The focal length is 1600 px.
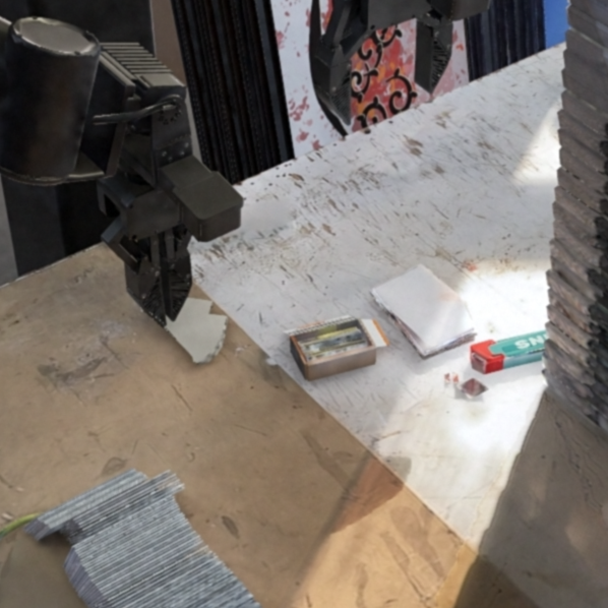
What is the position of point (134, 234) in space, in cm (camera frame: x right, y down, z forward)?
(-15.0, -6.2, 142.4)

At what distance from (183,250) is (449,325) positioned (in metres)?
0.269

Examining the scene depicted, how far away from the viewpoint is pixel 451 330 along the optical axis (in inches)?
60.80

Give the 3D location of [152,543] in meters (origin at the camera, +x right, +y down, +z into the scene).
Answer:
(-0.124, 0.195, 1.307)

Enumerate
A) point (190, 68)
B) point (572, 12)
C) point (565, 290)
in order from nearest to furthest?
point (572, 12)
point (565, 290)
point (190, 68)

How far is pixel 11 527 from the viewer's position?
1382mm

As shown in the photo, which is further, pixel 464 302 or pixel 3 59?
pixel 464 302

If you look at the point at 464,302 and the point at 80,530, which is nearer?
the point at 80,530

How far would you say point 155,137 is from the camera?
134.6cm

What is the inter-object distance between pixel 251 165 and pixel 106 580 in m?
1.309

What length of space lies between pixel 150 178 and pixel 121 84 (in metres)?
0.094

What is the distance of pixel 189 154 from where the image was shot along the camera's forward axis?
137.4cm

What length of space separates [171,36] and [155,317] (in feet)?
6.575

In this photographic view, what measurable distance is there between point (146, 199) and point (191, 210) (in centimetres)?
9.6

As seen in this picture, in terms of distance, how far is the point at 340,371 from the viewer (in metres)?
1.520

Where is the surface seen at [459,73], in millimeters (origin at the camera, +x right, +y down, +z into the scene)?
(242, -360, 2504)

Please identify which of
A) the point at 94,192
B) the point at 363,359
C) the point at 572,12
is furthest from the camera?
the point at 94,192

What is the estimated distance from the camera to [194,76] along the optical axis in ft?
8.346

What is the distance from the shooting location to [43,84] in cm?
127.8

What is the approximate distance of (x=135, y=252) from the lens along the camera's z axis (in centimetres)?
147.0

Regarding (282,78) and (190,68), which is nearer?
(282,78)

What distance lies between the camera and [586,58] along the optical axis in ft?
4.131

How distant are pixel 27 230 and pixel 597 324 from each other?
86.6cm
